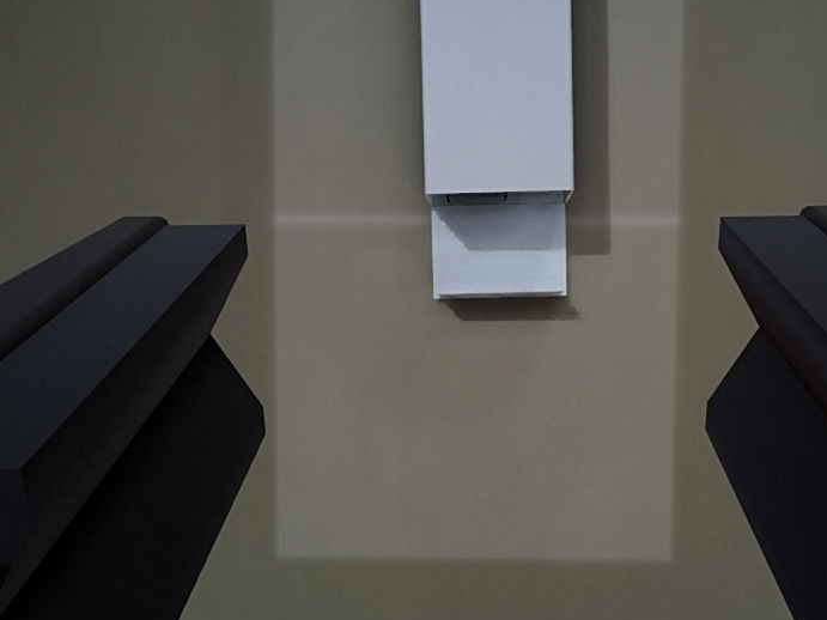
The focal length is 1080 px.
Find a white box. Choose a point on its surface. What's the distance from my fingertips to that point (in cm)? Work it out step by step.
Where the fingertips would meet: pixel (482, 324), depth ≈ 10.7 cm
White box: pixel (512, 147), depth ≈ 21.4 cm
Ahead = object depth - fingertip depth = 21.4 - 10.7 = 10.7 cm
Right of the fingertips ≈ 0.8 cm
Down from the fingertips ≈ -4.4 cm
Straight-line distance = √(ahead² + right² + down²) = √(10.7² + 0.8² + (-4.4)²) = 11.6 cm
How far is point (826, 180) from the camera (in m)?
0.23
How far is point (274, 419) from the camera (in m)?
0.24
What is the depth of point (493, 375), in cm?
24.0
